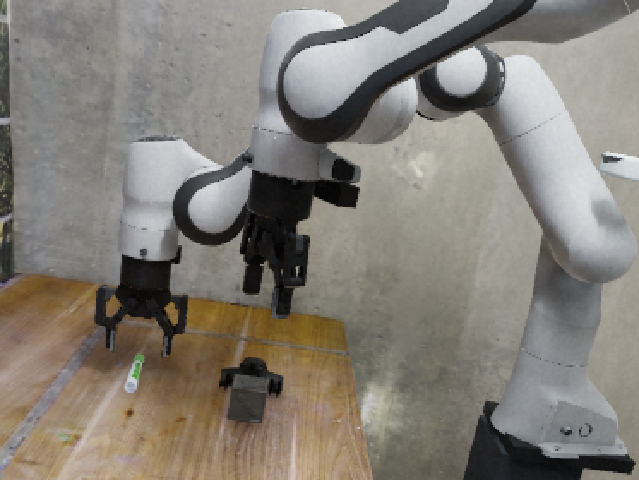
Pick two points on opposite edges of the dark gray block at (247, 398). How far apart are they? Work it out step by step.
True span ~ 7.5 cm
Endpoints: (244, 421), (251, 375)
Span in pixels = sqrt((251 - 244)**2 + (421 - 375)**2) = 47 px
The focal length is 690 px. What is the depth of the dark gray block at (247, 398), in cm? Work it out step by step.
Distance from the camera = focal length * true span / span in pixels = 690 * 7.5 / 47 = 110.1 cm
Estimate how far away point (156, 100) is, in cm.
147.1
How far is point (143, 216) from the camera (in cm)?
99.3
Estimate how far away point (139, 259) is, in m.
1.01
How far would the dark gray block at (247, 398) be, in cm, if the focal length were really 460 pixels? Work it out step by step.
Distance from the camera = focal length * true span / span in pixels = 460 * 7.5 / 47 = 73.4 cm
